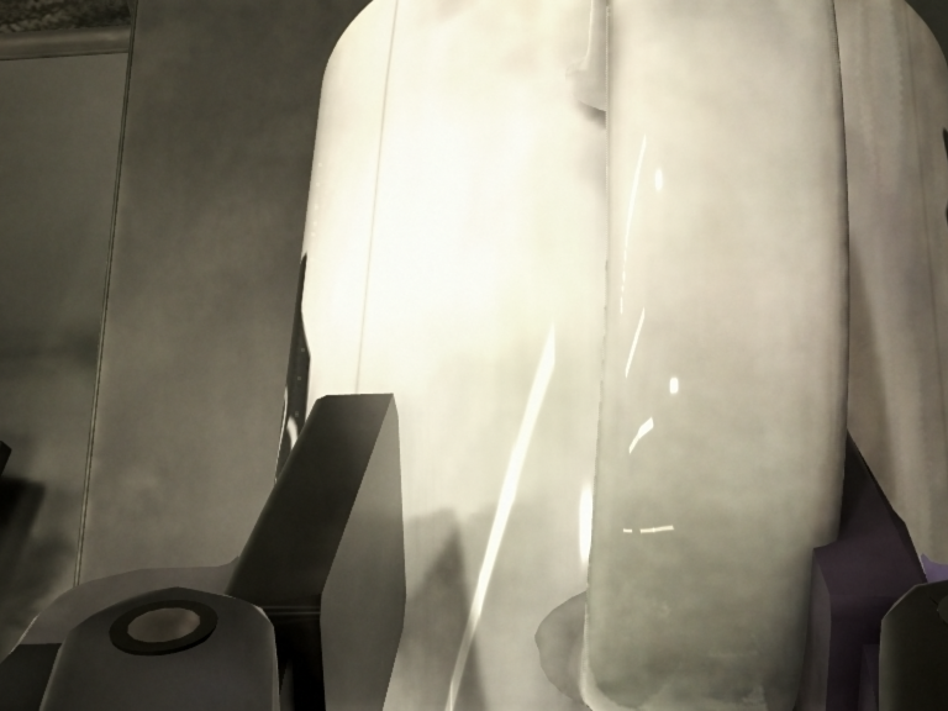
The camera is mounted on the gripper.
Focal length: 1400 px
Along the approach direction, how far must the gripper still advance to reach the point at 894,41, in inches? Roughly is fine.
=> Roughly 2 in.
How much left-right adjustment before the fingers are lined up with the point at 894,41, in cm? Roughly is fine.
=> I'd say 4 cm right.
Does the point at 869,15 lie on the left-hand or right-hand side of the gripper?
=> Confirmed: right.
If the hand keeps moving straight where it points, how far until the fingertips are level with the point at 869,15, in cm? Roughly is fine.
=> About 5 cm.
